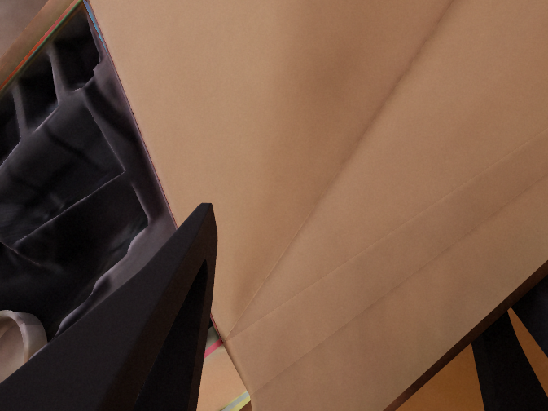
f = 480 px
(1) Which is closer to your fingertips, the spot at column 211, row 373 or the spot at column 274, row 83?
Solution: the spot at column 274, row 83
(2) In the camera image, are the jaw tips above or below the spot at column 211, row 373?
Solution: above
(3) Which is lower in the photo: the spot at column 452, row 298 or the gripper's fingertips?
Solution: the spot at column 452, row 298
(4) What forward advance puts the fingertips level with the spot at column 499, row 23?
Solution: around 0.9 in
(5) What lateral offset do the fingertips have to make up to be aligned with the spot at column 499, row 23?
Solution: right: 1.6 in
